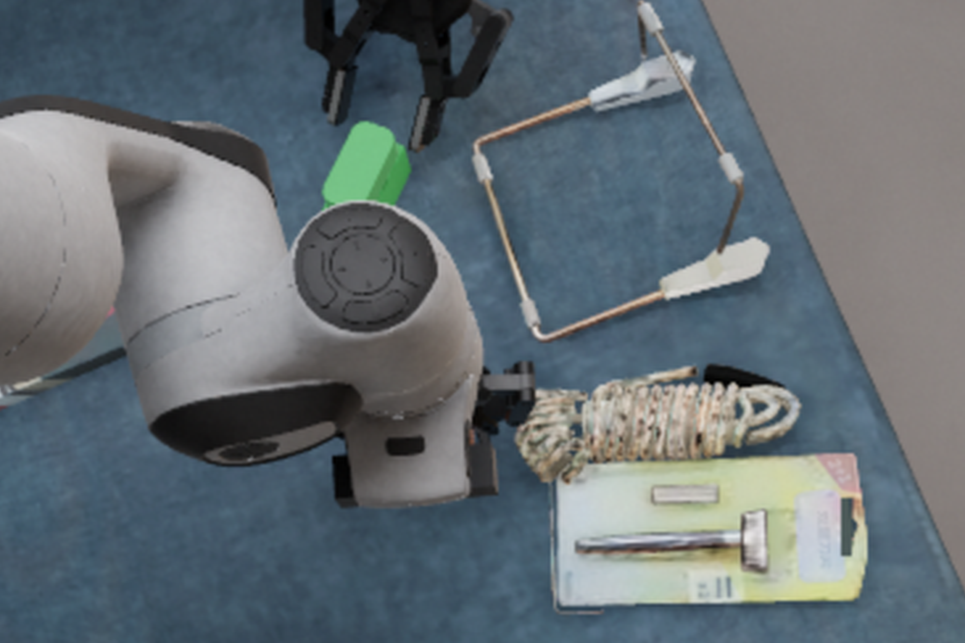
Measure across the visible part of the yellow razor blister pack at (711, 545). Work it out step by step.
Physical span ≈ 9.4 cm
Endpoints: (710, 458), (713, 603)
Span in the image = √((713 - 710)² + (603 - 458)²) = 145 px
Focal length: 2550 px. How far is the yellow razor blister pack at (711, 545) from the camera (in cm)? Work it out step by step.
Depth = focal length × physical span / span in the image = 2550 × 9.4 / 145 = 165.3 cm
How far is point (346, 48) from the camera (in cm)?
163.5
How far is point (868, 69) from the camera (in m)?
2.507
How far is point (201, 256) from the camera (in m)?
1.307
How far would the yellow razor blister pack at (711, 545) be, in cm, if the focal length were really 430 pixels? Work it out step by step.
Depth = focal length × physical span / span in the image = 430 × 9.4 / 145 = 27.9 cm
